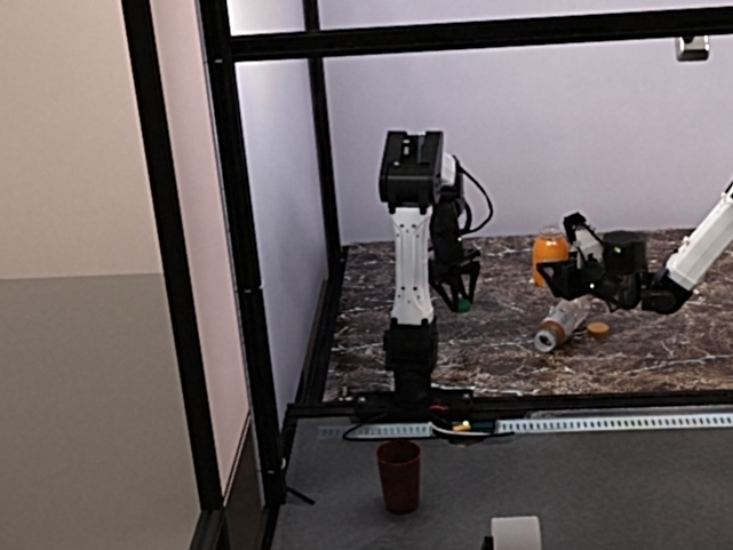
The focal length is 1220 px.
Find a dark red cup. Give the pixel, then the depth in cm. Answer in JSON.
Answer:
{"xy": [398, 491], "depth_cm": 177.9}

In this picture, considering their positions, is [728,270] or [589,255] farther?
[728,270]

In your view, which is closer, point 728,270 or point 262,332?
point 262,332

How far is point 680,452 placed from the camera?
1899mm

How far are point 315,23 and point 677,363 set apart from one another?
40.52 inches

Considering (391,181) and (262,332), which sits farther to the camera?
(391,181)

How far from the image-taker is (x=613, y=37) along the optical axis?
152.8cm

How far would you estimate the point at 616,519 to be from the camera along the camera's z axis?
1754 mm

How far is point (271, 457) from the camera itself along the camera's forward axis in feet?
5.980

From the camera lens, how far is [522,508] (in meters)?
1.795

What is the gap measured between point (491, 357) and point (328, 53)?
845mm

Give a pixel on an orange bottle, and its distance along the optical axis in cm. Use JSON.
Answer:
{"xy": [551, 236], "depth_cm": 217.0}

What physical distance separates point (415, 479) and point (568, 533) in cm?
23.2

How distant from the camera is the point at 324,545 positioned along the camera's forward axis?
1746mm

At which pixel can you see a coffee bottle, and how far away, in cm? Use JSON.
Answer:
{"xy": [568, 321], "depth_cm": 224.7}

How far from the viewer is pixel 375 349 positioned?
2291 mm

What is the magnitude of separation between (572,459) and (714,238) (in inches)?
16.69

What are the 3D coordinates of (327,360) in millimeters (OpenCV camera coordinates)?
(-75, 165, 2348)

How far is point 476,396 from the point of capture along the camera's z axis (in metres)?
2.107

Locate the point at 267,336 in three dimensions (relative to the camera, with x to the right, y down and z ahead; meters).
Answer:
(-0.143, 0.089, 1.750)
